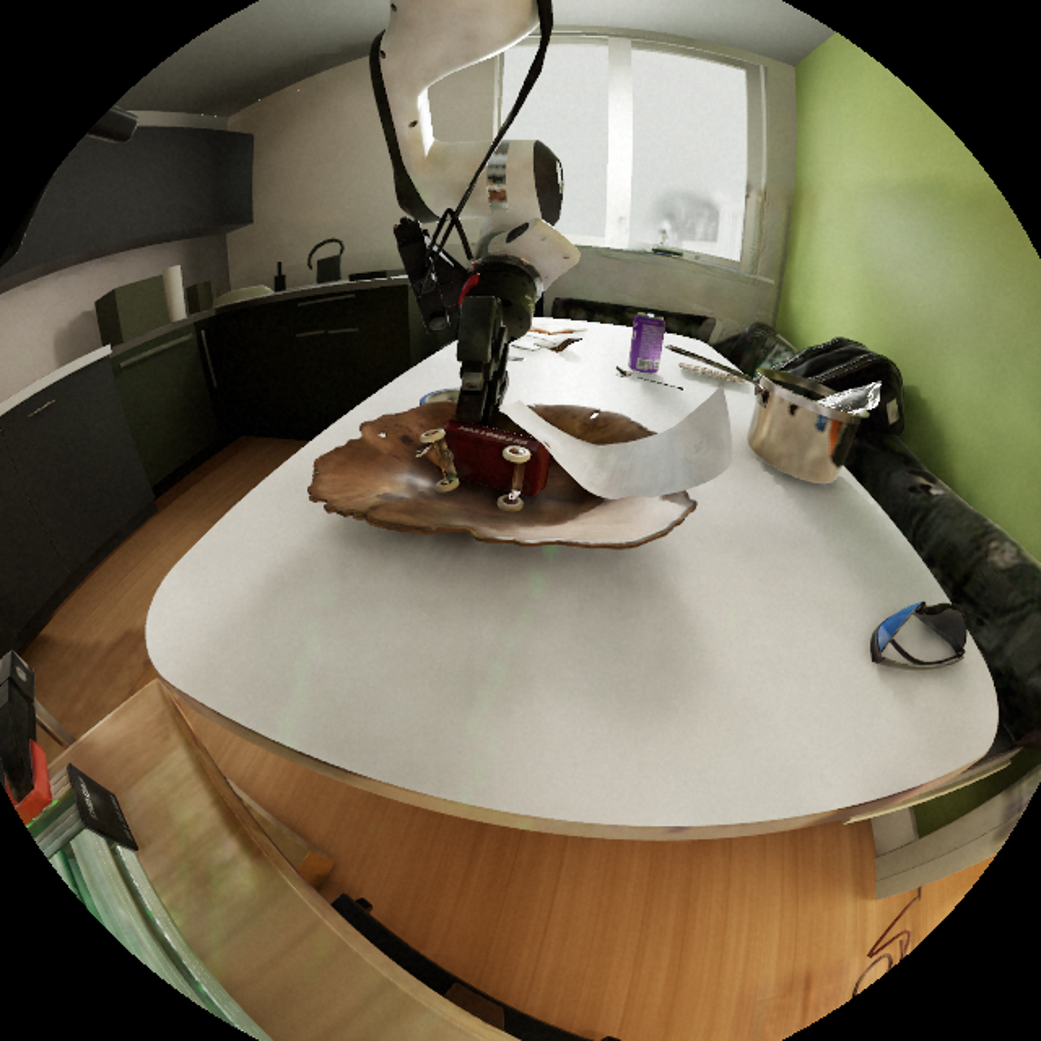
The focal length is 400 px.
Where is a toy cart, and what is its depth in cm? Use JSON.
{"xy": [451, 456], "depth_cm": 33.2}
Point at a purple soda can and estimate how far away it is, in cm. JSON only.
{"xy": [641, 334], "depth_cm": 70.4}
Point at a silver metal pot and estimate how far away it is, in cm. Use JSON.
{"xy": [791, 431], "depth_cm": 40.2}
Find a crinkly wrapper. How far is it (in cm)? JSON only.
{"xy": [862, 400], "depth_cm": 33.6}
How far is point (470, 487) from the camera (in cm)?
35.3
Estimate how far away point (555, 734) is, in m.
0.183
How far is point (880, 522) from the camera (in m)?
0.354
